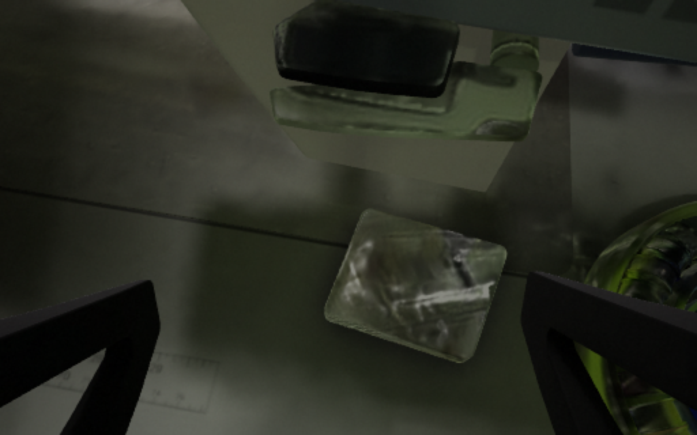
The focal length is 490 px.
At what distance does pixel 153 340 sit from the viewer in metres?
0.116

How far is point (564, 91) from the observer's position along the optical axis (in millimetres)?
268

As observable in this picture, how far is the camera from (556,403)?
0.099 m

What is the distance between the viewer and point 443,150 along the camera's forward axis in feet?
0.711

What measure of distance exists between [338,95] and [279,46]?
2.0 centimetres

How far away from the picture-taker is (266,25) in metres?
0.170

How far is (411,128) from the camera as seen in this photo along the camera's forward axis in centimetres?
12.6

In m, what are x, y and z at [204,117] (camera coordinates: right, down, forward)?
(-0.075, -0.052, 0.258)

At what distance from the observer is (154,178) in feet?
0.795

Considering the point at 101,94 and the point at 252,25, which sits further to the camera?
the point at 101,94

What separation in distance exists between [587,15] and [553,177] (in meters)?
0.134

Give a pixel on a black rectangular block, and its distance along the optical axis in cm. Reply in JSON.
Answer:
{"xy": [424, 95], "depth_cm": 12.4}

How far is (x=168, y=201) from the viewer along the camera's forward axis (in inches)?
9.34

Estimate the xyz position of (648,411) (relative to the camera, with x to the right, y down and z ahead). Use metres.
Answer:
(0.111, 0.071, 0.181)

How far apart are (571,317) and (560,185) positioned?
0.549 ft

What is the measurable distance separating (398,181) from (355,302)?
6.8 cm

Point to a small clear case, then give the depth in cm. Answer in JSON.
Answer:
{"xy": [430, 303], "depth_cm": 20.6}

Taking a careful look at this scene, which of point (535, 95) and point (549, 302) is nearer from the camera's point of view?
point (549, 302)

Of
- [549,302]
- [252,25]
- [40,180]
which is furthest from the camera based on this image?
[40,180]
